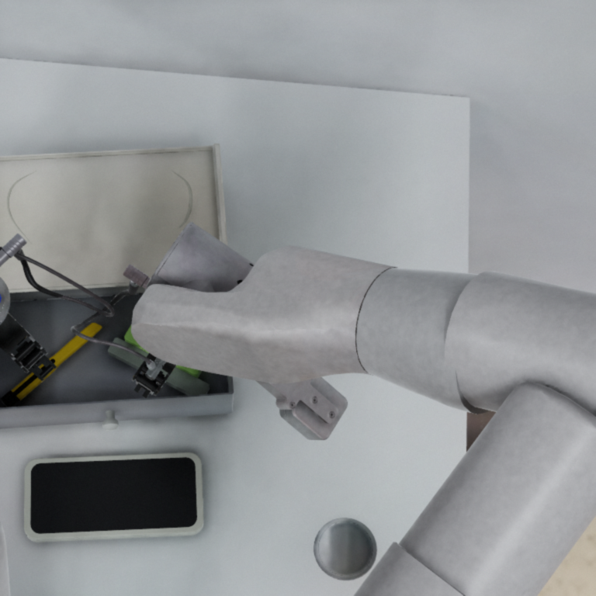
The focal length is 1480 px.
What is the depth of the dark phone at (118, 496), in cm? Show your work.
True size: about 16.3 cm
Opposite edges: (24, 500), (202, 493)
Apparent size = sqrt((202 - 24)^2 + (500 - 493)^2) = 178 px
Depth = focal length * true size / apparent size = 1480 * 16.3 / 178 = 135.5 cm
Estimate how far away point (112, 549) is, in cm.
135.5
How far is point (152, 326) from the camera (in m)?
1.04
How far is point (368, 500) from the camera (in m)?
1.39
